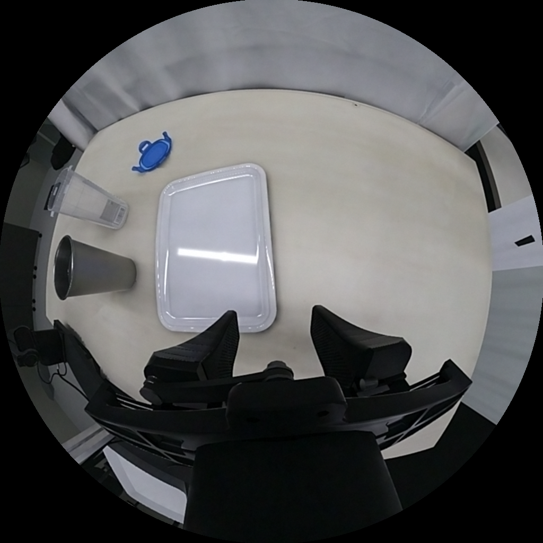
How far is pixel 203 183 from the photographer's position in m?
0.280

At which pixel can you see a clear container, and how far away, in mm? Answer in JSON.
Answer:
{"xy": [80, 191], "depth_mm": 168}

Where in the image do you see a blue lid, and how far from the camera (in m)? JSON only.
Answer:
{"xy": [155, 149], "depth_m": 0.302}

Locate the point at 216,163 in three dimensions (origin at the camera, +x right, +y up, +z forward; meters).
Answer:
(-0.097, 0.192, 0.285)

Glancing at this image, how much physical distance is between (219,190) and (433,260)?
0.379 metres

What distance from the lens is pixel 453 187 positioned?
0.778 ft

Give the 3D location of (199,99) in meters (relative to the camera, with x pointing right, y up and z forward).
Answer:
(-0.183, 0.437, 0.311)

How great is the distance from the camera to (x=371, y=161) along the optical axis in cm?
25.9

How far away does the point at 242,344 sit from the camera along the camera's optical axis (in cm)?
25.8

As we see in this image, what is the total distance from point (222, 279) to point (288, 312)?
0.104 m

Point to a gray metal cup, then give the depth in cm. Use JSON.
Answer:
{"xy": [98, 265], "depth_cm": 19.0}

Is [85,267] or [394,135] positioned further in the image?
[394,135]

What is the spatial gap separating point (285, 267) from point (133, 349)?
13.01 inches

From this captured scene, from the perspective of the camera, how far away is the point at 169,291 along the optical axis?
0.272 m

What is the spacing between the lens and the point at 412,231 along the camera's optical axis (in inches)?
9.60

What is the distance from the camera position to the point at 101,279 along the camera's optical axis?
0.643 feet

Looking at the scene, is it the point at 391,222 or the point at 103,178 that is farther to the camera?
the point at 103,178

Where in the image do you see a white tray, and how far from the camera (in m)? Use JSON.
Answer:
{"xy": [204, 254], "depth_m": 0.270}

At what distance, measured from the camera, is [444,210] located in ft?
0.782

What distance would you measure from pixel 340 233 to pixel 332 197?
2.30 inches
